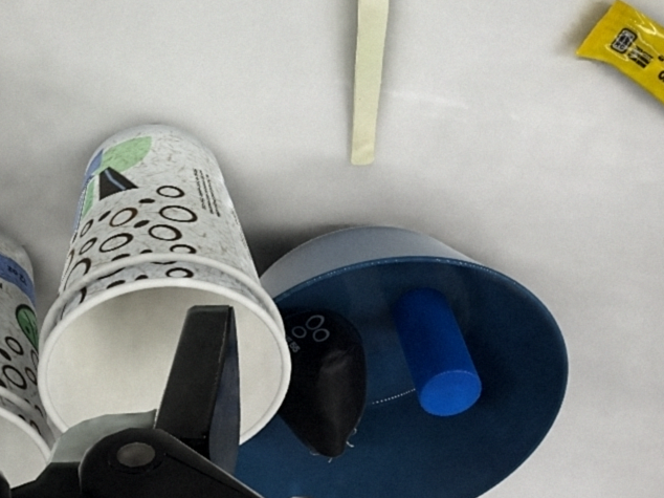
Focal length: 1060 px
what is distance of the blue cylinder seen at (432, 320) to the camera
(in m) Round it. Return JSON.
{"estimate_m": 0.51}

Camera distance of the yellow packet seen at (626, 34), in m? Round it. Return JSON.
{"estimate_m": 0.46}

Find the distance between point (364, 277) and the camera. (in m) Round it. Return JSON.
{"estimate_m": 0.52}

Given point (29, 380) and point (87, 308), return the one closer to the camera. Return JSON.
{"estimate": "point (87, 308)"}

How far are the yellow packet seen at (626, 34) and point (8, 437) from each other, in m? Round it. Return JSON.
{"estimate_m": 0.32}

Looking at this photo, what's the depth of point (8, 437), in m? Round it. Return JSON.
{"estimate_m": 0.45}

The blue cylinder seen at (432, 320) from point (427, 377), distance, in m? Round it. Return JSON.
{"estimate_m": 0.04}

